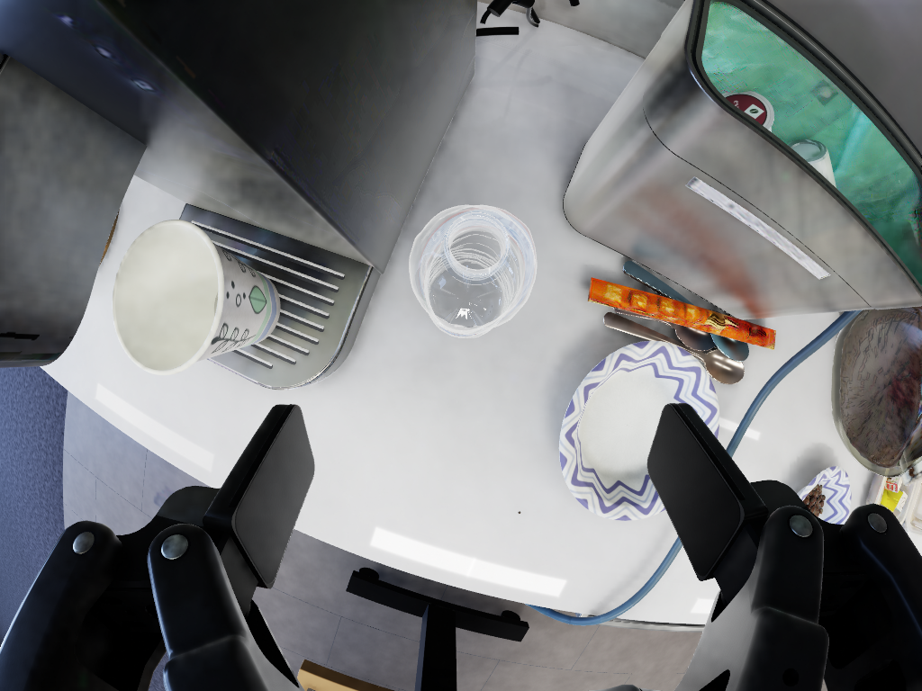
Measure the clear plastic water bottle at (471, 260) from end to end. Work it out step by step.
Physical span: about 5.9 cm
Edge pixels: (443, 210), (505, 321)
Span in pixels = sqrt((505 - 443)^2 + (321 - 210)^2) = 127 px
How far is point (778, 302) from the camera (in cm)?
25.5
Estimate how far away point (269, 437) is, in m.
0.07
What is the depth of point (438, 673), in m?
0.76
